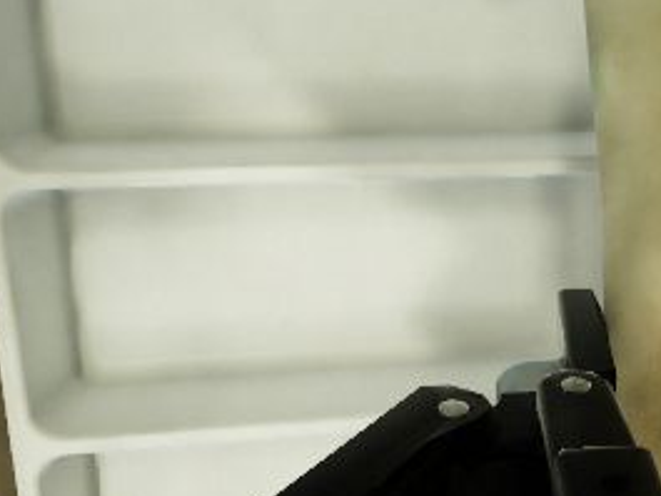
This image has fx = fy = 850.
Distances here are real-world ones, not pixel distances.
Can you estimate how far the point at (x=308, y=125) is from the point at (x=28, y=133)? 9.2 cm
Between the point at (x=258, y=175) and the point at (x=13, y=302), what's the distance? 8.8 cm
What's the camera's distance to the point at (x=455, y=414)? 11.7 cm
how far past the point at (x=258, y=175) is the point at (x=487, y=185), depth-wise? 4.3 cm
